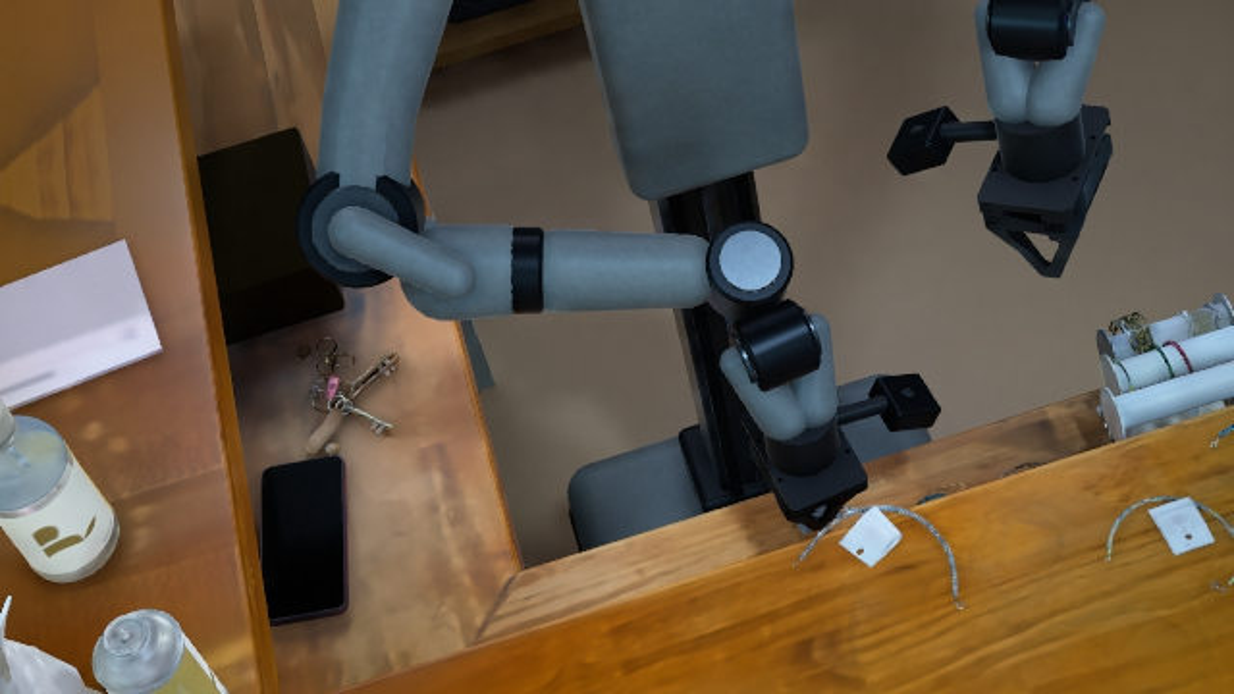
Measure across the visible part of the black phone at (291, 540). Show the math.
Physical span ≈ 8.0 cm
Opposite edges: (260, 540), (348, 540)
Span in pixels = 348 − 260 = 88 px
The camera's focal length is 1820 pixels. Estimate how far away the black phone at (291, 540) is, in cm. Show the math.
Distance = focal length × physical span / span in pixels = 1820 × 8.0 / 88 = 165.5 cm
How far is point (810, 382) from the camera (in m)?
1.345
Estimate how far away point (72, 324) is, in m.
1.524
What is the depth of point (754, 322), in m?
1.328
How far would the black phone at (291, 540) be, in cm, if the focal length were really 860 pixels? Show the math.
Distance = focal length × physical span / span in pixels = 860 × 8.0 / 88 = 78.2 cm
